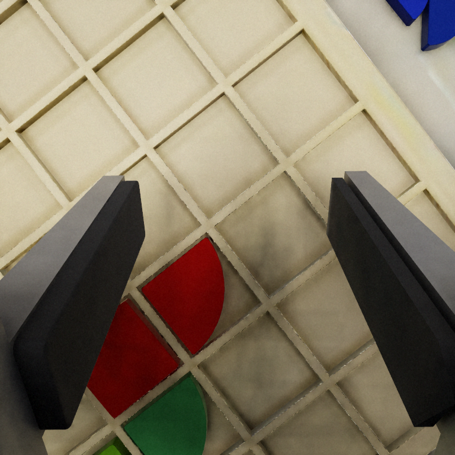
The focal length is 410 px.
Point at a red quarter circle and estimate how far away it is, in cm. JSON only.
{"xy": [182, 284], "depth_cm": 11.8}
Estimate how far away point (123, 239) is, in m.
0.066
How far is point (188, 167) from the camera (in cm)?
12.2
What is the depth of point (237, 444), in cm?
12.2
